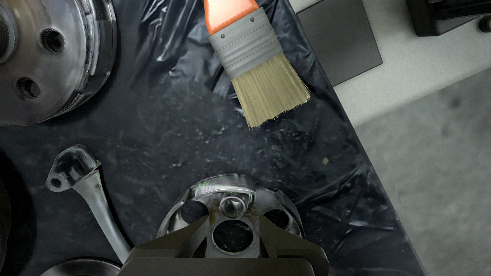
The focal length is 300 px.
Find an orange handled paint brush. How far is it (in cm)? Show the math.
Position in the image: (275, 92)
Opposite edges: (223, 67), (279, 42)
Span in pixels = sqrt((279 - 223)^2 + (67 - 42)^2) = 61 px
True span ≈ 3.7 cm
Depth = focal length * true span / span in pixels = 300 * 3.7 / 61 = 18.2 cm
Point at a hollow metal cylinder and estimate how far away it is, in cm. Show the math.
Position in the image: (226, 205)
Opposite edges: (220, 203), (247, 208)
Span in pixels = sqrt((247 - 220)^2 + (208 - 203)^2) = 27 px
True span ≈ 1.9 cm
Depth = focal length * true span / span in pixels = 300 * 1.9 / 27 = 21.1 cm
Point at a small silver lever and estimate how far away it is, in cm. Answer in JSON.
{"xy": [63, 169], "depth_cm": 20.7}
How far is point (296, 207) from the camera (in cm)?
22.8
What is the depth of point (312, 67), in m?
0.198
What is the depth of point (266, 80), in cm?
18.7
